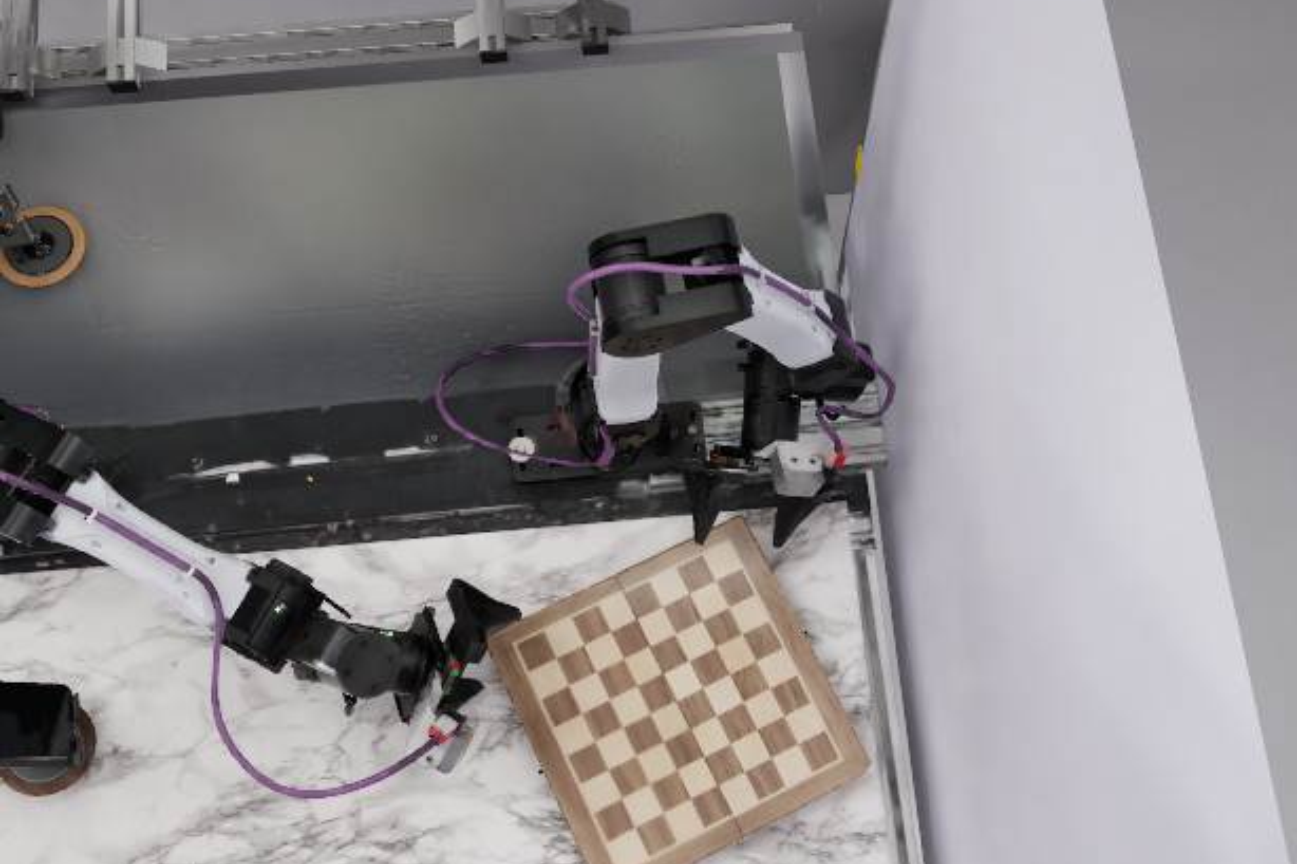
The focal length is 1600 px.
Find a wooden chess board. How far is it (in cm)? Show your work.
Position in the image: (715, 655)
Opposite edges: (610, 576), (740, 840)
Span in pixels = √((740 - 610)² + (840 - 576)²) = 294 px
Physical span ≈ 29.2 cm
Depth = focal length × physical span / span in pixels = 1600 × 29.2 / 294 = 158.9 cm
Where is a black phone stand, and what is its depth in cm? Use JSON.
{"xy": [36, 776], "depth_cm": 154.4}
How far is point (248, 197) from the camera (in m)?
1.772
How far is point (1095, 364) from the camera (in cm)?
91.3
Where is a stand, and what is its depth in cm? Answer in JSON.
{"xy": [51, 239], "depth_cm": 173.0}
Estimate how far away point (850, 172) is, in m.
1.831
